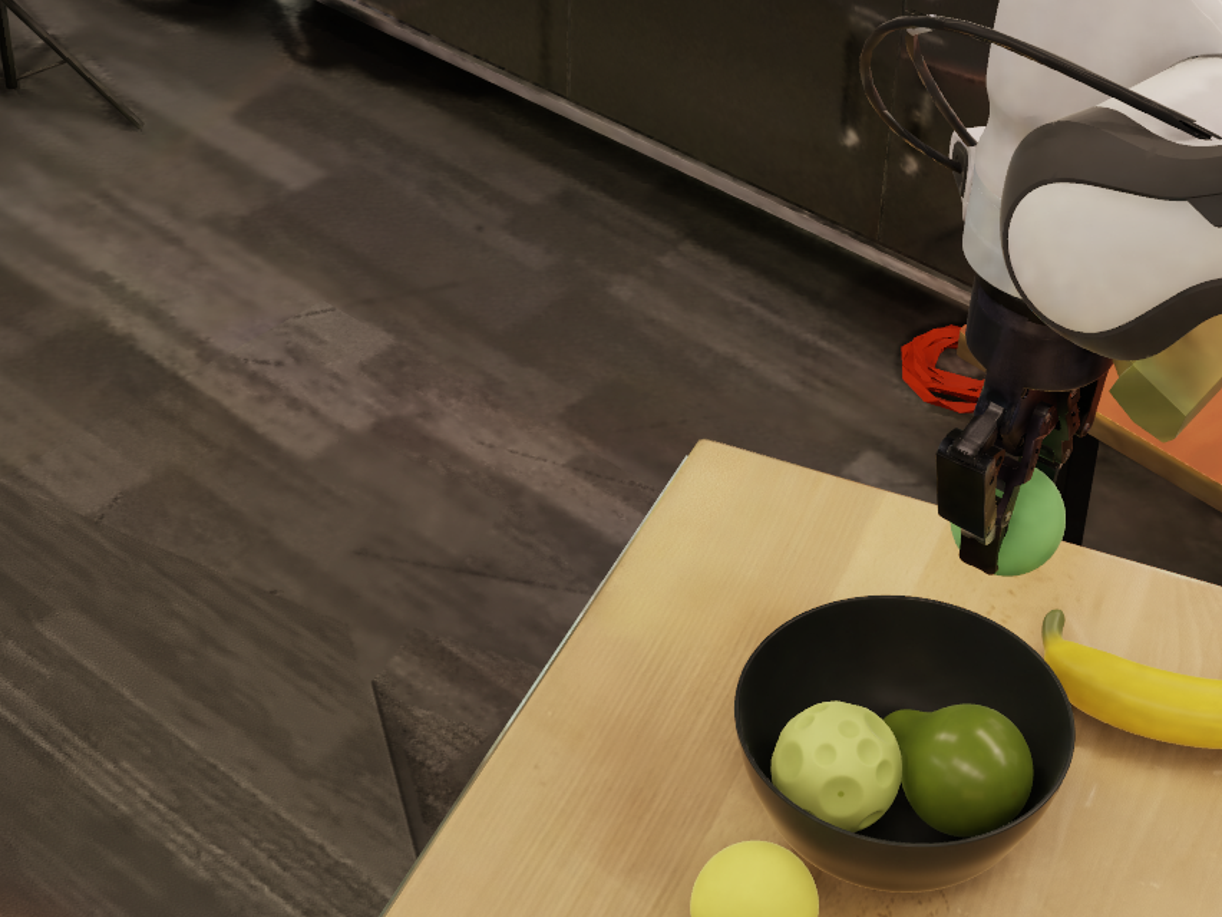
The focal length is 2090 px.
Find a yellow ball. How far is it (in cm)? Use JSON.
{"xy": [740, 889], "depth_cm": 95.2}
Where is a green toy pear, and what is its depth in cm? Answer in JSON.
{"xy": [951, 746], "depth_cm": 102.1}
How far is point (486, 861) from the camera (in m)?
1.022
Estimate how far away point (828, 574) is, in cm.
121.0
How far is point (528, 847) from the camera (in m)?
1.032
